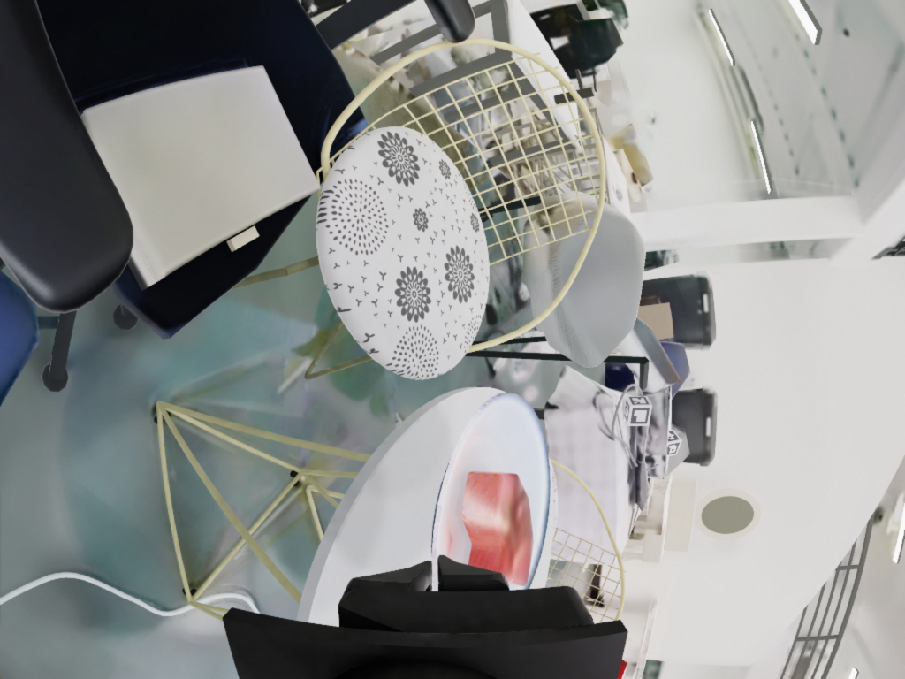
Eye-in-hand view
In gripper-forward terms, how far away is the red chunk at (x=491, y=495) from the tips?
About 1.2 inches.

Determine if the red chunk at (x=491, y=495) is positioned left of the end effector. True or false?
False.

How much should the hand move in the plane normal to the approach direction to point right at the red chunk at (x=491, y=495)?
Right 1.1 inches; up 1.2 inches.

